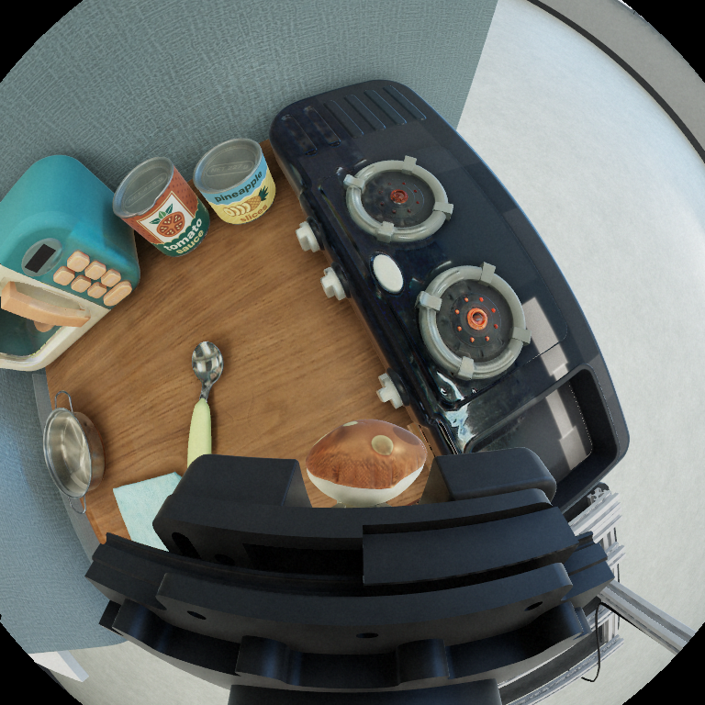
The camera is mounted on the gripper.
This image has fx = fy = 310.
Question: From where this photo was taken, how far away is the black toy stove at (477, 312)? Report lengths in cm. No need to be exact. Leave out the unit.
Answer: 20

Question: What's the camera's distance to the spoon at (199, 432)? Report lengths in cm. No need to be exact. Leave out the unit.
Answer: 23

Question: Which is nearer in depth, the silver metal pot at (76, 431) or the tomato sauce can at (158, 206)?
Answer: tomato sauce can

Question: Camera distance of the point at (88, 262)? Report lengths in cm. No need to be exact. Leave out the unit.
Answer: 18

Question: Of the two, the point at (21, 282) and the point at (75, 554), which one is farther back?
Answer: point at (75, 554)

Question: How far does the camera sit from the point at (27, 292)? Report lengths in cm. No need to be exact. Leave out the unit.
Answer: 16

